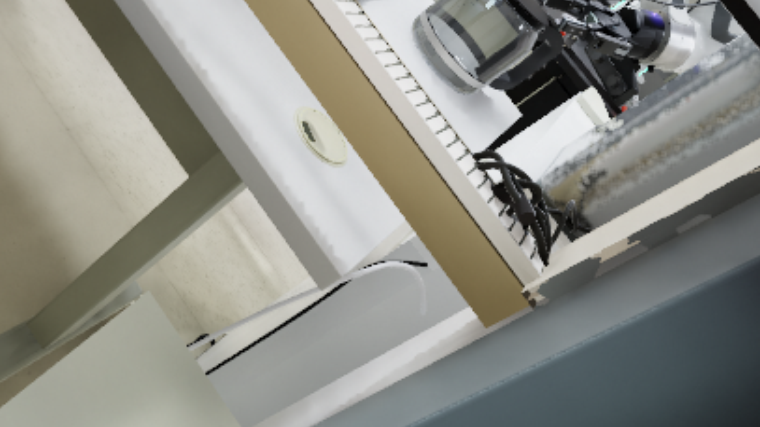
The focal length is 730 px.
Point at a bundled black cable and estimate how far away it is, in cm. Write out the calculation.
Location: (520, 204)
Opposite edges: (492, 151), (550, 242)
Size in pixels = √((550 − 492)² + (242 − 151)²) = 108 px
Actual size ≈ 8.0 cm
Depth = focal length × actual size ÷ size in pixels = 730 × 8.0 ÷ 108 = 54.1 cm
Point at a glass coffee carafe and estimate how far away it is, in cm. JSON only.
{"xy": [445, 32], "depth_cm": 104.4}
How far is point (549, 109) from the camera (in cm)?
156.9
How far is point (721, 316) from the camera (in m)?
0.369
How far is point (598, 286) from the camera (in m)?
0.473
